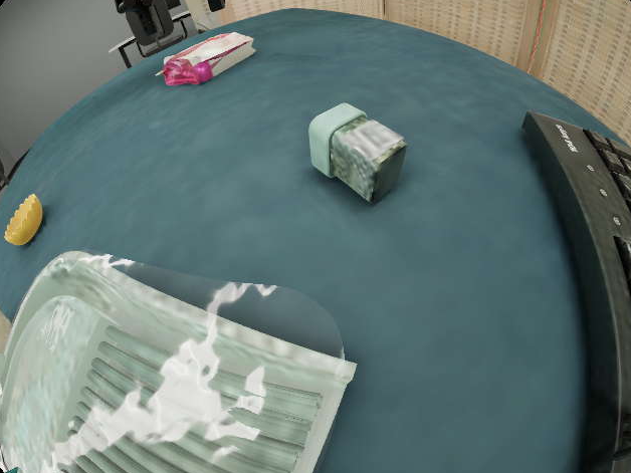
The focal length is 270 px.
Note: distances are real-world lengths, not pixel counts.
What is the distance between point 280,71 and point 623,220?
0.251 metres

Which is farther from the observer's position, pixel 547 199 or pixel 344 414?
pixel 547 199

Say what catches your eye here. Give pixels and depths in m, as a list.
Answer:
- drink pouch (214,62): 0.213 m
- yellow scalloped cup (27,215): 0.123 m

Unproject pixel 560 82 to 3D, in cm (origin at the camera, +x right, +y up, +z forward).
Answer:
(48.2, 30.4, 31.3)

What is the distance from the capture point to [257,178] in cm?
12.1

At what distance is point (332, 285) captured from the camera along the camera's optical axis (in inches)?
3.41

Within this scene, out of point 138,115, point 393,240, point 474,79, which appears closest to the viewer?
point 393,240

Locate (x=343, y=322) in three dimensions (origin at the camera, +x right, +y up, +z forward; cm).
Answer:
(0.8, -2.6, 7.9)

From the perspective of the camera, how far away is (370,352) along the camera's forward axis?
73 mm

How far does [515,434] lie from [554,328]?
38 mm

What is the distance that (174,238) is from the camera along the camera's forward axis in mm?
108

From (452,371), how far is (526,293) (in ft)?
0.130

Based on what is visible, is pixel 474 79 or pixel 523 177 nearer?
pixel 523 177

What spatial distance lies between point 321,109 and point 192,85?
162 millimetres

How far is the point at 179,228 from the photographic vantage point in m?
0.111

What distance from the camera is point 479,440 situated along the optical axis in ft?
0.168

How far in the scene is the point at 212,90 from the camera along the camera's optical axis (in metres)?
0.200

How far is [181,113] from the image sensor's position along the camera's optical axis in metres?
0.183
